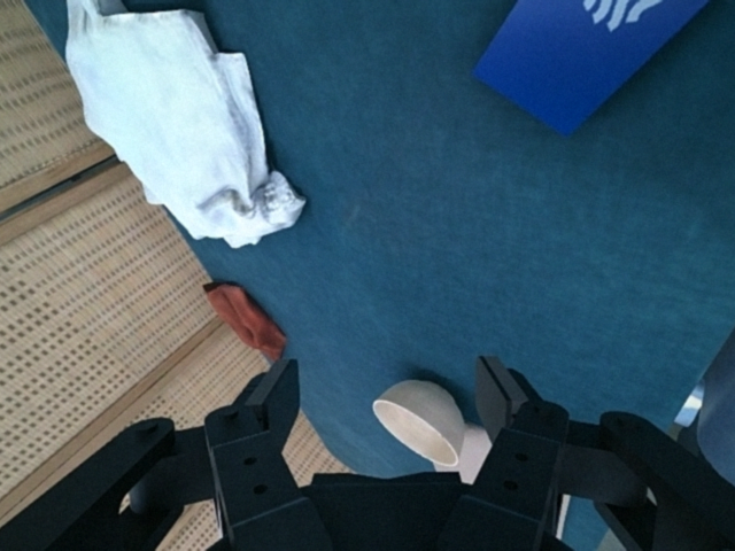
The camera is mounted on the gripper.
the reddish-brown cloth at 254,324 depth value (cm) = 67.7
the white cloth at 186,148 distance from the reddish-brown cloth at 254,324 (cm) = 37.0
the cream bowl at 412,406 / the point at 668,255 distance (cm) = 29.3
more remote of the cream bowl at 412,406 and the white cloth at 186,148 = cream bowl
